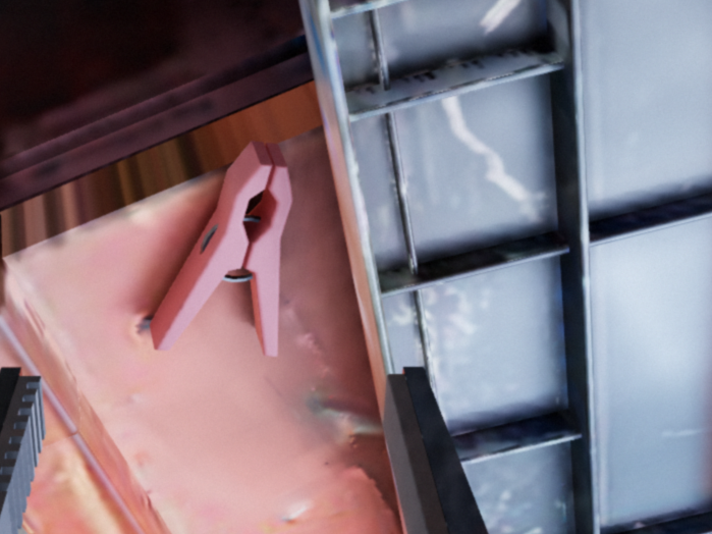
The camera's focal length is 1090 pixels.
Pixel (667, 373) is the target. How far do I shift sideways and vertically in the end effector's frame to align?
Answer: Right 4.5 in, then down 1.6 in.
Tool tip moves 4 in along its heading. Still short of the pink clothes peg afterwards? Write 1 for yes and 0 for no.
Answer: 0
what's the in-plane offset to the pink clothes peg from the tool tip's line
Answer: Right 0.2 in, then up 0.3 in.
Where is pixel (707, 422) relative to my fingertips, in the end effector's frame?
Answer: Right 5.1 in, then down 2.3 in, then forward 3.1 in.
